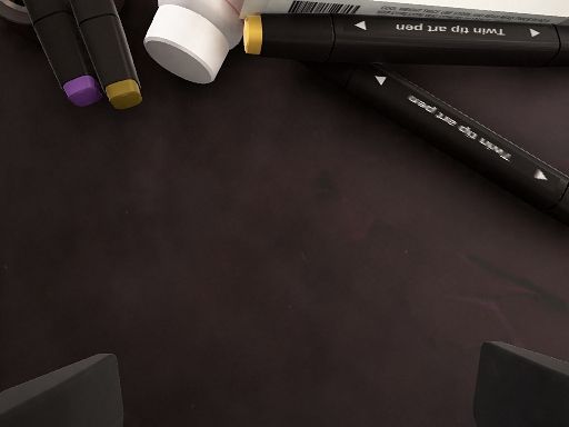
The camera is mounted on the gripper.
[request] Give an estimate of the distance between the black marker at (511,49) and the point at (557,2).
[reply] 0.026 m.
[request] So how far away from us is the point at (98,414) in this picture?
[reply] 0.066 m.
[request] Find the distance between the point at (98,414) and the point at (93,410).
[reply] 0.002 m.
[request] Can you tell me which is farther away, the point at (93,410) or the point at (545,8)?
[reply] The point at (545,8).
[request] Quick one: depth of the black marker at (511,49)?
[reply] 0.167 m.
[request] Estimate the camera's range to the point at (100,67).
[reply] 0.152 m.
